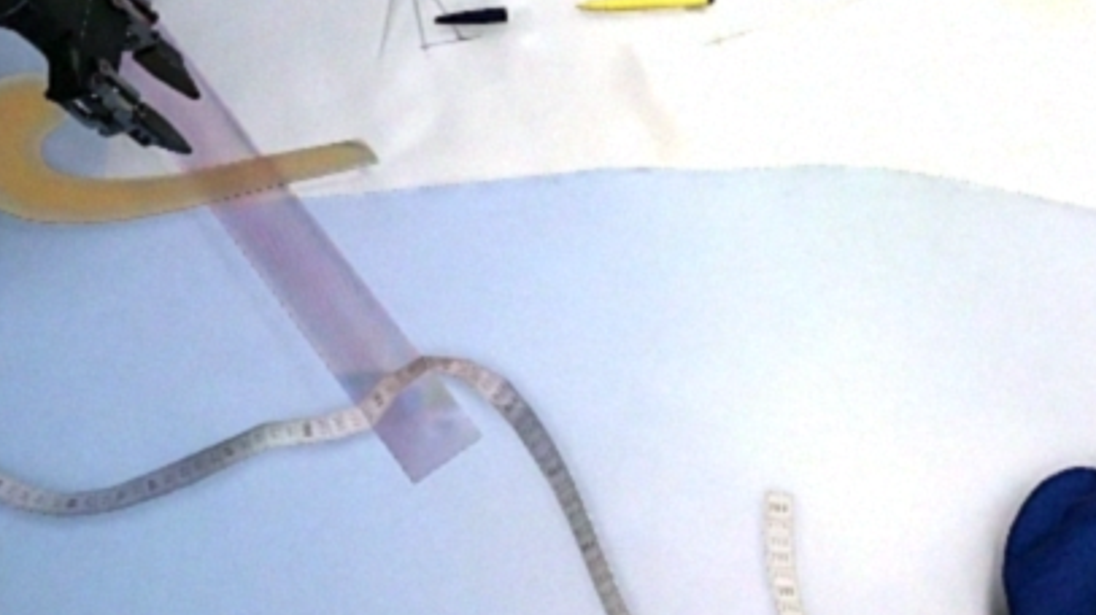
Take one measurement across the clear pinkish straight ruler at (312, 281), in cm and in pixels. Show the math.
True span ≈ 5.2 cm
Edge pixels: (282, 304), (345, 257)
Apparent span = √((345 - 282)² + (304 - 257)²) = 79 px
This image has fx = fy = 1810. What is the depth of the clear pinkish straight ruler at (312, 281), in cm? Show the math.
Distance from the camera = focal length × true span / apparent span = 1810 × 5.2 / 79 = 119.1 cm
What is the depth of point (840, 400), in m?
1.12
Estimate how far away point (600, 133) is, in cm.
123.4
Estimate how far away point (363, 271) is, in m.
1.18
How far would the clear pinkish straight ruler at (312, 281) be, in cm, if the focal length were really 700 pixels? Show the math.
Distance from the camera = focal length × true span / apparent span = 700 × 5.2 / 79 = 46.1 cm
